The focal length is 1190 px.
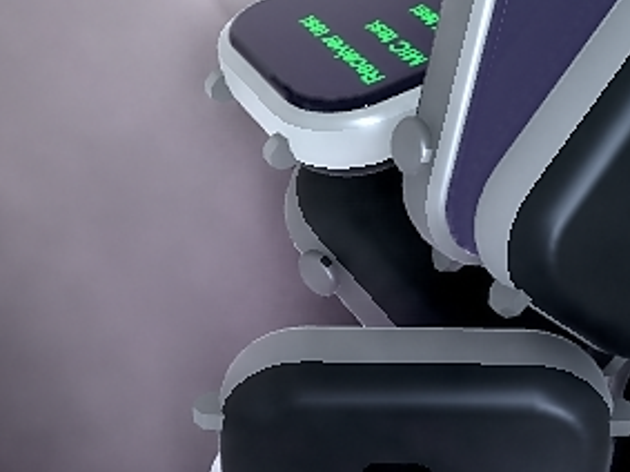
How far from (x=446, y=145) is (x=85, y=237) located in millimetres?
66

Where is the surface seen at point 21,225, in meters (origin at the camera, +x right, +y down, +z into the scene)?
(-0.043, -0.001, 0.174)

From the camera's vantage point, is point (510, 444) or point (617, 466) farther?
point (617, 466)

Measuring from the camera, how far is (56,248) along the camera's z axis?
0.569 feet

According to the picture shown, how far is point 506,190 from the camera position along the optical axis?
0.12m

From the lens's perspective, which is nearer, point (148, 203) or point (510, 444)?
point (510, 444)

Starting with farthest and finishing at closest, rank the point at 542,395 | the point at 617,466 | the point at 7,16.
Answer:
the point at 7,16, the point at 617,466, the point at 542,395

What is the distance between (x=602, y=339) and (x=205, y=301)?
6.0cm

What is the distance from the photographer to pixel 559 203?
12.2 centimetres

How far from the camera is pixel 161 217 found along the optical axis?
173 mm

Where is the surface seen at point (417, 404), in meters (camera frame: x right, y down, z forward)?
(0.011, 0.018, 0.127)

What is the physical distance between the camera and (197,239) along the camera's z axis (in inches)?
6.80

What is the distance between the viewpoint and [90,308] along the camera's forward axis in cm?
17.2

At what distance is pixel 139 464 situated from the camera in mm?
169

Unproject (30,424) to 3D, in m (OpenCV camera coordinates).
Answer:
(-0.040, 0.027, 0.170)

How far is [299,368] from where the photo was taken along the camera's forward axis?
129 millimetres

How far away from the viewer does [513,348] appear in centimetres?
12.9

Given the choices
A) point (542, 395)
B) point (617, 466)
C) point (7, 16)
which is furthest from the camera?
point (7, 16)

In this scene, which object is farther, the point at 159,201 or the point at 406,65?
the point at 159,201

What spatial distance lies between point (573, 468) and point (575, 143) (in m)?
0.04

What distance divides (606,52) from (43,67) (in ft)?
0.29

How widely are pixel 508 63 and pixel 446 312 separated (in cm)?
3.3
